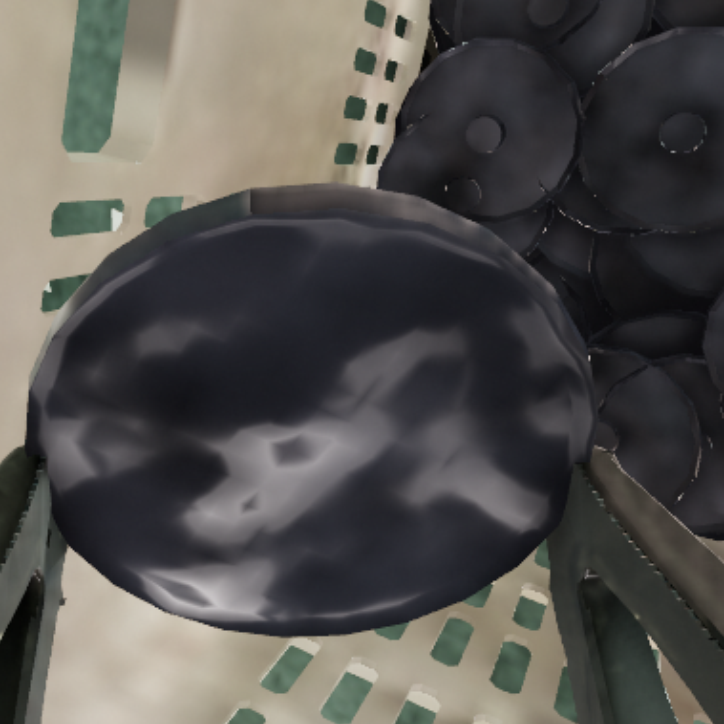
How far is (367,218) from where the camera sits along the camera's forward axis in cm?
8.3

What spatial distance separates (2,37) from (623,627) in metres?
0.13

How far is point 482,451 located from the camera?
105 mm

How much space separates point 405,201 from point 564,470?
42 mm

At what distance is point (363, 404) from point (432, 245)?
21 millimetres

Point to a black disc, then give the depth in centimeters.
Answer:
[209, 444], 10.0 centimeters

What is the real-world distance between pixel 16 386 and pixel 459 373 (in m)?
0.11

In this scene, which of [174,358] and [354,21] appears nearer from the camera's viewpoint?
[174,358]

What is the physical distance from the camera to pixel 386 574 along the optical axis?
0.12 meters

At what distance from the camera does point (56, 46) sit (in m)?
0.15

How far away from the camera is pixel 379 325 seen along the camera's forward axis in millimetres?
93

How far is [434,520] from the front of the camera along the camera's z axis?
11.2 centimetres

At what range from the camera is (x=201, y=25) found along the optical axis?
0.19m

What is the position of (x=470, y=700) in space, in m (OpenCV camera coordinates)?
(0.026, 0.084, 0.224)

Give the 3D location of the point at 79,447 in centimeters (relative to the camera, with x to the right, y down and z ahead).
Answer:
(-3.4, 1.0, 9.8)

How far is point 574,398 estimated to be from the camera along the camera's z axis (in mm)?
101
